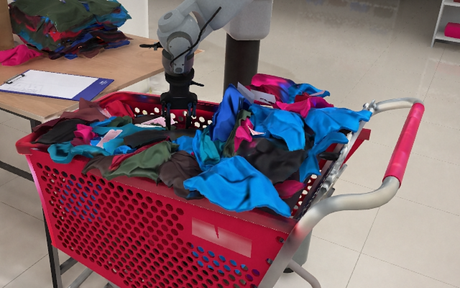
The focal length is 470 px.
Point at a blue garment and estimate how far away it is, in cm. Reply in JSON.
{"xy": [249, 187], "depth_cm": 89.4}
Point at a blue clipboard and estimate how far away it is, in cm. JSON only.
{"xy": [80, 86], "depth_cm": 170.9}
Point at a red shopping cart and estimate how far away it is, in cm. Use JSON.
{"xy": [277, 235], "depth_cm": 94.2}
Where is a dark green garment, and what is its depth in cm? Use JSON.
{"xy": [146, 158], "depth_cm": 104.9}
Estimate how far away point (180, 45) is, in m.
1.023
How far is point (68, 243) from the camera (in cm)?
136.7
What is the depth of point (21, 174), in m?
2.482
